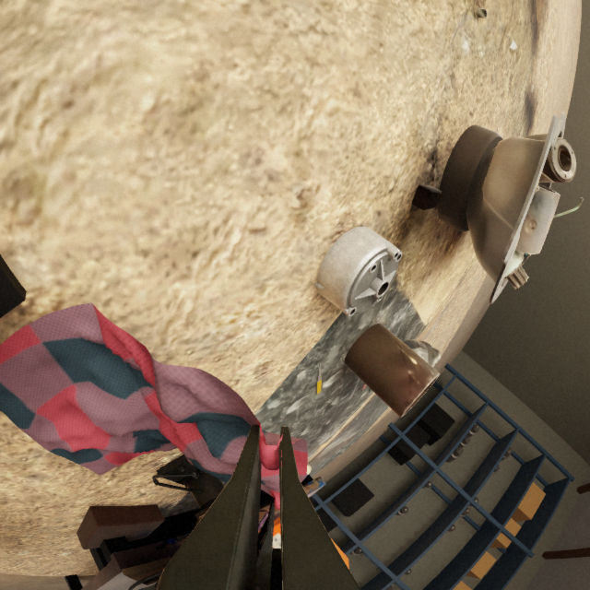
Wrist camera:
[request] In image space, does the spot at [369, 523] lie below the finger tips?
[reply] yes
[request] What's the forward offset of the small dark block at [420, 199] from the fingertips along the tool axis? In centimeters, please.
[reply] 30.0
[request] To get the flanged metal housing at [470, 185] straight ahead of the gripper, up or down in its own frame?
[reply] up
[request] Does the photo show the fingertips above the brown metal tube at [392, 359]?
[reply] no
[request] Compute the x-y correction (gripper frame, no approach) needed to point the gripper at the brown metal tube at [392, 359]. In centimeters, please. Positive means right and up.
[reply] (18.2, -18.3)
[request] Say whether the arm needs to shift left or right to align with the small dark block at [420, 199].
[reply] right
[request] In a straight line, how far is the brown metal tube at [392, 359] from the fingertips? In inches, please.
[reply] 16.4
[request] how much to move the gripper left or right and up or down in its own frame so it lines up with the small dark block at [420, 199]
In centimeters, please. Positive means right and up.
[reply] (18.3, 9.3)
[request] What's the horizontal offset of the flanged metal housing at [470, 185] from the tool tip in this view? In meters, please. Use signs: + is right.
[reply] 0.278
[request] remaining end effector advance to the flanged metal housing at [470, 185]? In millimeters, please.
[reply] 319
